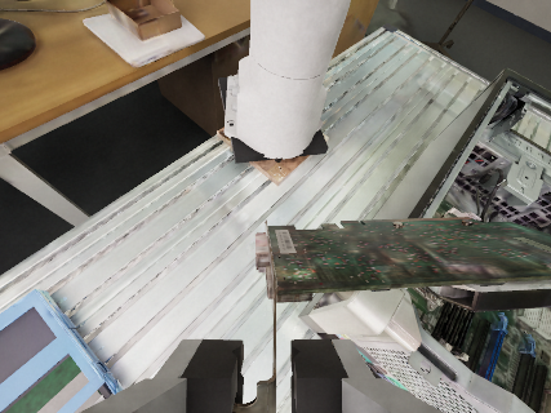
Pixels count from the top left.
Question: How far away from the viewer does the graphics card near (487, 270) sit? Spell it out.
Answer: nine centimetres

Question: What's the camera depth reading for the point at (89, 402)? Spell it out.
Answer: twenty-four centimetres

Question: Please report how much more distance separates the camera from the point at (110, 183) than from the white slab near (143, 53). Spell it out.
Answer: sixty-four centimetres

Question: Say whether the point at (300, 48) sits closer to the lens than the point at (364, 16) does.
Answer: yes

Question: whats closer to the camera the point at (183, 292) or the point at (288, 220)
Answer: the point at (183, 292)

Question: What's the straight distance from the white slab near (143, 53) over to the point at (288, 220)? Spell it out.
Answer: sixty-one centimetres

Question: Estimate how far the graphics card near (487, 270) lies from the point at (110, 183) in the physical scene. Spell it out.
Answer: one hundred fifty-two centimetres

